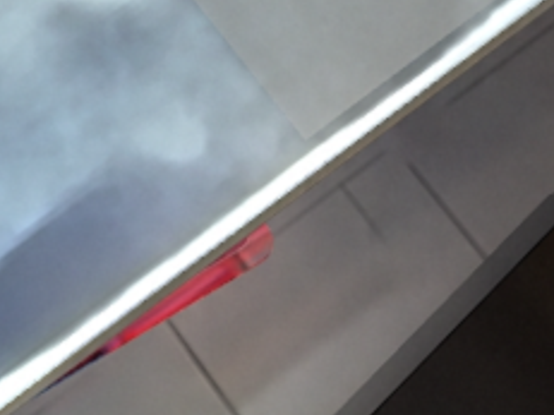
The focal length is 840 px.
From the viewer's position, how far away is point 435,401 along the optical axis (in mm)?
887

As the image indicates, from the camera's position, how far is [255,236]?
592 millimetres

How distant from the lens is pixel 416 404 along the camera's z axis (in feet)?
2.906

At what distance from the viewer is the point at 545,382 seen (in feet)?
2.933
